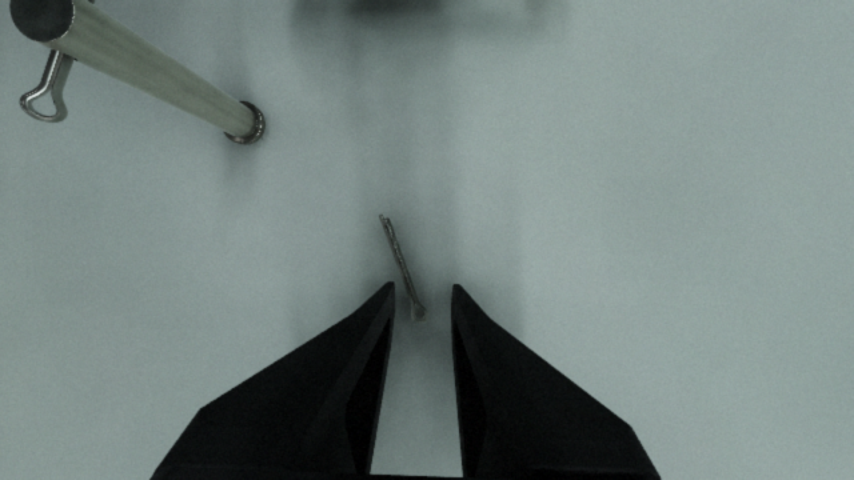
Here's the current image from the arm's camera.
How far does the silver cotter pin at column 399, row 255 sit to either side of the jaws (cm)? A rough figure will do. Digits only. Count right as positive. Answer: -1
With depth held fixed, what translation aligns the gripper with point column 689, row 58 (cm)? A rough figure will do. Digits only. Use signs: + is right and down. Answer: (12, -9)
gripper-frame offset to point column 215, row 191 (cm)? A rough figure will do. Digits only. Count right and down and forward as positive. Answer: (-9, -4, 2)
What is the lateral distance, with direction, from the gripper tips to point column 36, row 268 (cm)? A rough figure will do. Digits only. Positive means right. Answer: -18
